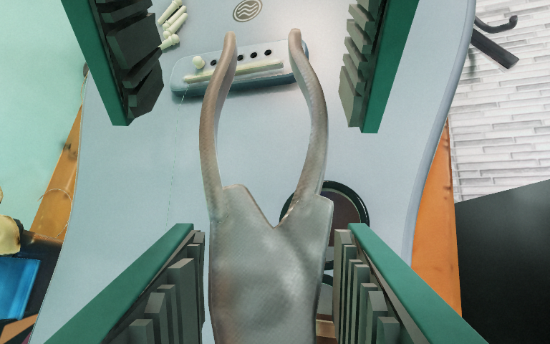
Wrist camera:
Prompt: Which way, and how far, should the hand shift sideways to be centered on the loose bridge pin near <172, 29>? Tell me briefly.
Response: It comes to 86 millimetres to the left.

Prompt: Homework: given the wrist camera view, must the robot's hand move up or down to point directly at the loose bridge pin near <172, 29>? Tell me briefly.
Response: Move the hand up.

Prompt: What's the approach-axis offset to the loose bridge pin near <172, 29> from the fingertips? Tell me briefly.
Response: That'd be 211 millimetres.

